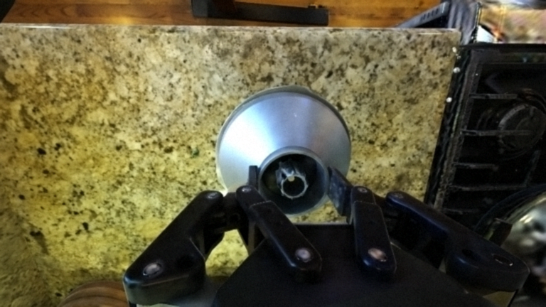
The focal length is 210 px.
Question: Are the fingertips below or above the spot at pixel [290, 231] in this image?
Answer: above

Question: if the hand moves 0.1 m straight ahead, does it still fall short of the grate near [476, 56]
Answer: yes

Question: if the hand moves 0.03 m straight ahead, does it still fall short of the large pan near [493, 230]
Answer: yes

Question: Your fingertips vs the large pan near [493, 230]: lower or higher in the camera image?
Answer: higher

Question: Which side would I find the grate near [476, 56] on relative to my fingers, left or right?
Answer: right

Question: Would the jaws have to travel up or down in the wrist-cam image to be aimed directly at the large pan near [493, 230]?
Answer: down

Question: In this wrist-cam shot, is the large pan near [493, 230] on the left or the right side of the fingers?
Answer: right

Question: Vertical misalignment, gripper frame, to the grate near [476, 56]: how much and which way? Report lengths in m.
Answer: 0.108 m up

